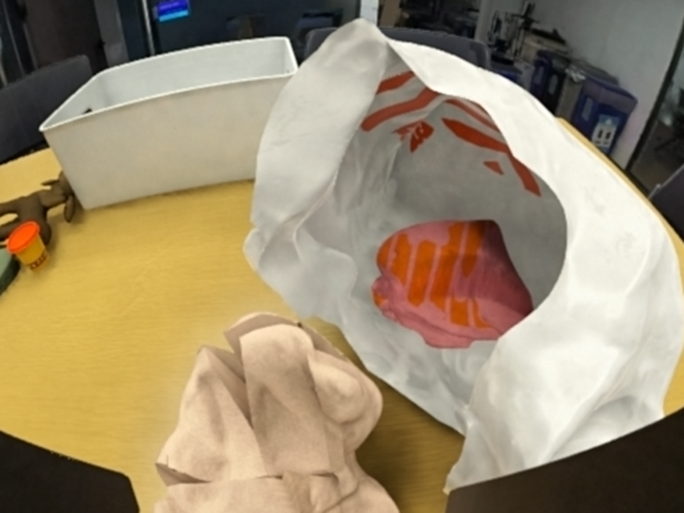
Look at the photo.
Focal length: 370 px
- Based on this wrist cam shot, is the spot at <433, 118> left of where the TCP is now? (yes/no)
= no
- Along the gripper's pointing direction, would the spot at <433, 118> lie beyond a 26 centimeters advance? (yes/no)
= yes
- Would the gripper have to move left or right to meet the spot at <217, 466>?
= left
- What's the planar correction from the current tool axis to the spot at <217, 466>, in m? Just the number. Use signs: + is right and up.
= -0.058, -0.070
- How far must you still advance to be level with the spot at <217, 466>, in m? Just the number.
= 0.110
